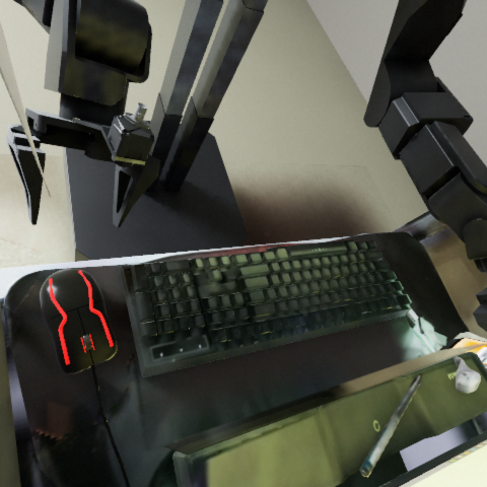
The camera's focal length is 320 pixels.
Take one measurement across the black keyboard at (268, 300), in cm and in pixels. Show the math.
Physical span ~ 13.6 cm
Opposite edges: (258, 251), (277, 345)
Span in pixels = sqrt((277 - 258)**2 + (345 - 251)**2) = 96 px
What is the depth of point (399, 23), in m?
0.553
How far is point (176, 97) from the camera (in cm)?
80.4
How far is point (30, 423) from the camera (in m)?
0.323
